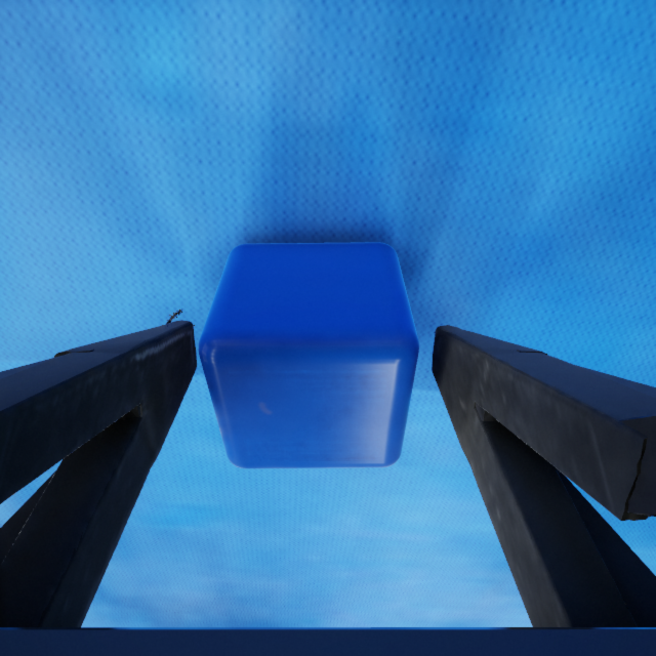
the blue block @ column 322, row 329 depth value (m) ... 0.077
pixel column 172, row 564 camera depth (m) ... 0.226
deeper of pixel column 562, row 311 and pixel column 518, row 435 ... pixel column 562, row 311
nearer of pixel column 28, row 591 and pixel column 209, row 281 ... pixel column 28, row 591
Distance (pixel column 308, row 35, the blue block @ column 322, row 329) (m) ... 0.054
